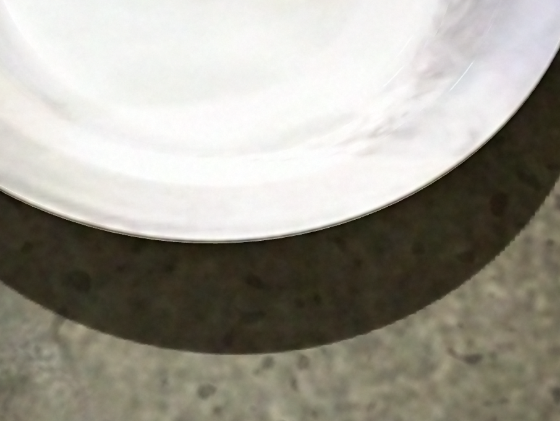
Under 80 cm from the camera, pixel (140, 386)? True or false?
True.
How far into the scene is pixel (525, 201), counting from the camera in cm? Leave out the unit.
41.2
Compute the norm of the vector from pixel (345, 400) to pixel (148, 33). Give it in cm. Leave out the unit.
12.7
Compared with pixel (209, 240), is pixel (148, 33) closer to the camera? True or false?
False.
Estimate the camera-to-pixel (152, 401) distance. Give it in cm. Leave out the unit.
38.3
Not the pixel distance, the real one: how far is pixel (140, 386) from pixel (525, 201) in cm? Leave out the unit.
12.9
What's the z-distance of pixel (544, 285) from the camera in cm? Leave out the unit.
40.3
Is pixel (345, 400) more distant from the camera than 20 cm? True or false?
True.
